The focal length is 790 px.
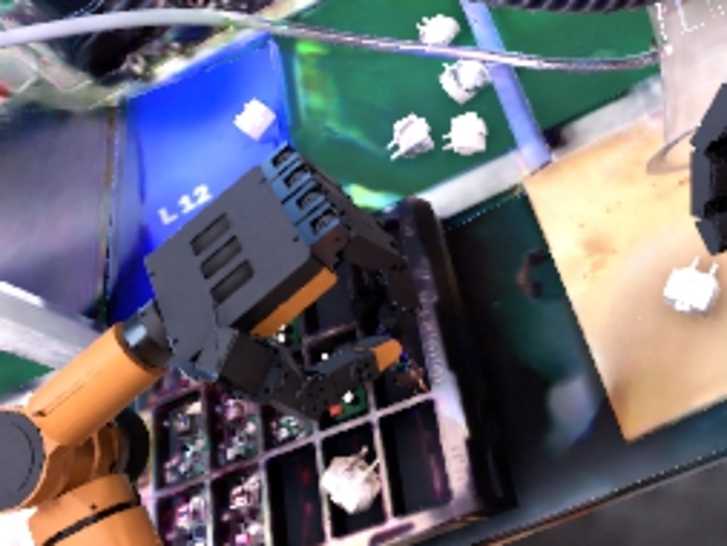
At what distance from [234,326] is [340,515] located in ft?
1.109

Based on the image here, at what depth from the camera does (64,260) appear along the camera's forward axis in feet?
4.109

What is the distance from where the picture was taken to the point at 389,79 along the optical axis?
1086 mm

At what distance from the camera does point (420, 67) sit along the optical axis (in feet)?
3.499

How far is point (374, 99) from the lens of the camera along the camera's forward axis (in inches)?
42.71

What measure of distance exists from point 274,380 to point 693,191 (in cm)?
33.7

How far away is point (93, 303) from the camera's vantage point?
1185 mm

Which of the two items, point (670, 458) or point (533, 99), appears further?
point (533, 99)

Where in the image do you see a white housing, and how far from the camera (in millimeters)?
[354,481], 785 millimeters

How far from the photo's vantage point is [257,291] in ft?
1.797

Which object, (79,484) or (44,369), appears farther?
(44,369)

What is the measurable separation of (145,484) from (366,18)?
2.272 feet

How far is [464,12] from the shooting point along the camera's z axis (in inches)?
41.99

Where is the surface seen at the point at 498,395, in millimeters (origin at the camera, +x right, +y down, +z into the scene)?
(144, 129, 830)

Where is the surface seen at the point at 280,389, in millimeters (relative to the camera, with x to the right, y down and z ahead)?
(-54, 78, 542)

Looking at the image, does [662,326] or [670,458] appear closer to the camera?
[670,458]

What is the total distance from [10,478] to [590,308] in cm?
54.2

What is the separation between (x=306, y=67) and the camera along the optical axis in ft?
3.856
